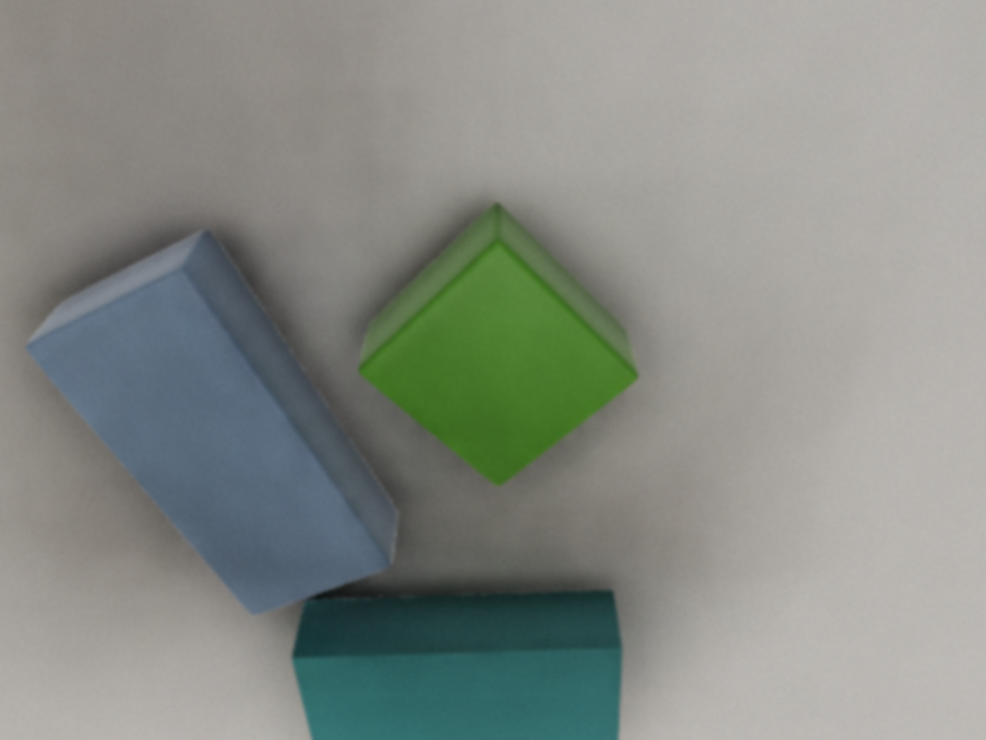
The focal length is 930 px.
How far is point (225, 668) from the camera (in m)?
0.189
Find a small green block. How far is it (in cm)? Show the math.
Position in the image: (475, 380)
Edges: (418, 276), (573, 431)
Size in pixels = sqrt((573 - 418)^2 + (431 - 276)^2) = 219 px
Real size: about 3.1 cm
Depth = focal length * real size / size in pixels = 930 * 3.1 / 219 = 13.2 cm
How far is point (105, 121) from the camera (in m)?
0.126
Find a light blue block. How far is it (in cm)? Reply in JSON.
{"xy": [155, 329], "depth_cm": 12.7}
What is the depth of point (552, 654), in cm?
16.2
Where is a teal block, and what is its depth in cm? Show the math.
Position in the image: (540, 694)
Edges: (297, 680), (621, 669)
Size in pixels = sqrt((621 - 297)^2 + (680 - 669)^2) = 324 px
Real size: about 5.8 cm
Depth = focal length * real size / size in pixels = 930 * 5.8 / 324 = 16.6 cm
